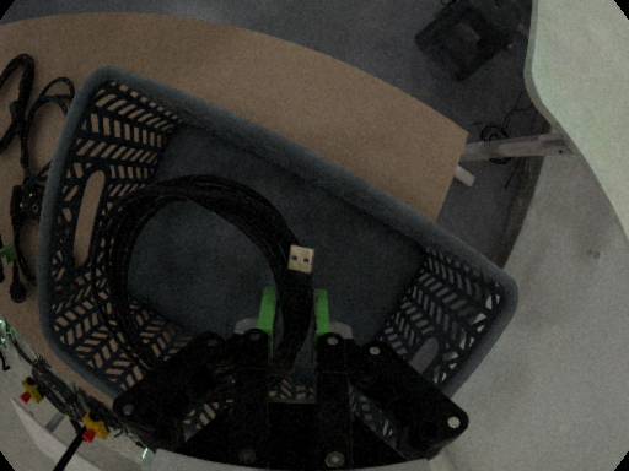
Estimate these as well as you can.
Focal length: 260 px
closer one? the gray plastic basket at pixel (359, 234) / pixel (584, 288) gray plastic basket at pixel (359, 234)
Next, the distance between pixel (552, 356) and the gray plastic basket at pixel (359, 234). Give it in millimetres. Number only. 1206
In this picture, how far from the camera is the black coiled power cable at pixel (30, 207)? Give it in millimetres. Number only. 186
